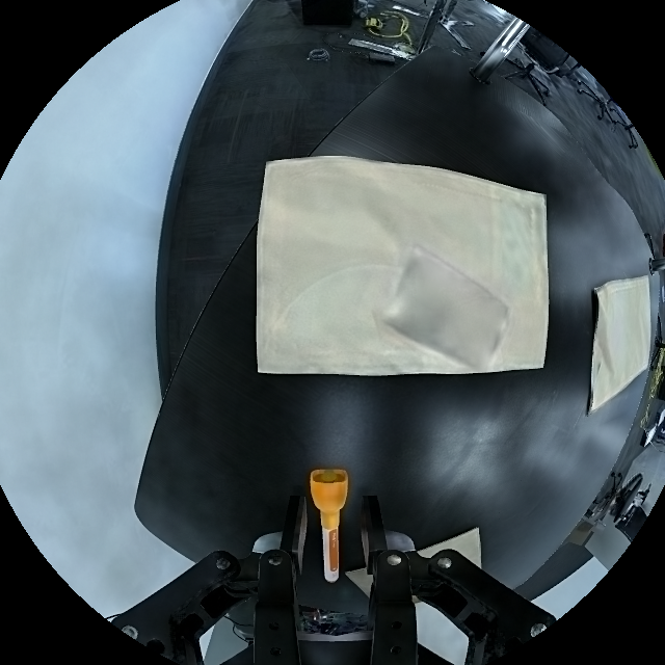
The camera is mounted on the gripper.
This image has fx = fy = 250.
Input: Could you check which is nearer to the camera, the spot at (230, 115) or the spot at (568, 184)? Answer in a sentence.
Output: Out of the spot at (230, 115) and the spot at (568, 184), closest to the camera is the spot at (568, 184).
Input: Could you check which is nearer to the camera, the spot at (365, 417) or the spot at (367, 65)? Answer in a sentence.
Output: Out of the spot at (365, 417) and the spot at (367, 65), closest to the camera is the spot at (365, 417).
Input: Estimate the distance from the camera to the spot at (520, 424). Answer in a sentence.
Output: The spot at (520, 424) lies at roughly 122 mm from the camera.
Input: The beige paper at (611, 297) is how far from the orange marker at (330, 539)? Answer in a sentence.
Output: The direct distance between the orange marker at (330, 539) and the beige paper at (611, 297) works out to 273 mm.
